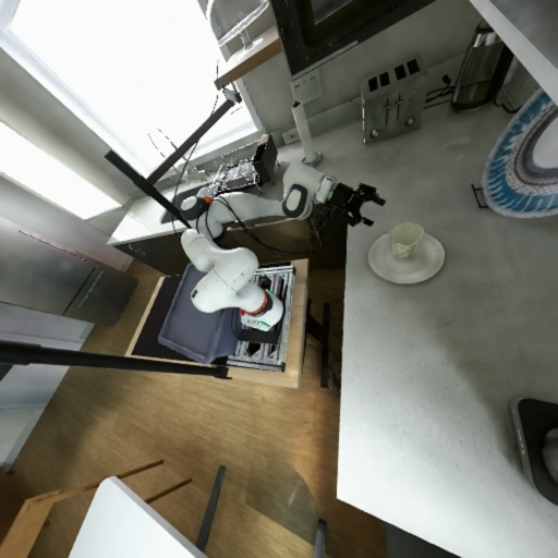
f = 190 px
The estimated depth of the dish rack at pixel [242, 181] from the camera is 118.7 cm.
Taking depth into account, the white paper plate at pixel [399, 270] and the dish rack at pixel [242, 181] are 101.6 cm apart.
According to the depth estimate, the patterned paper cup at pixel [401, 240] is 68.2 cm from the camera.
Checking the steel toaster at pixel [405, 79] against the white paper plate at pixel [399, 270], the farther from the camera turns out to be the steel toaster.
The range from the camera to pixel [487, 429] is 43.4 cm.
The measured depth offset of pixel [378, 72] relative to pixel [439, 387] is 46.3 cm.
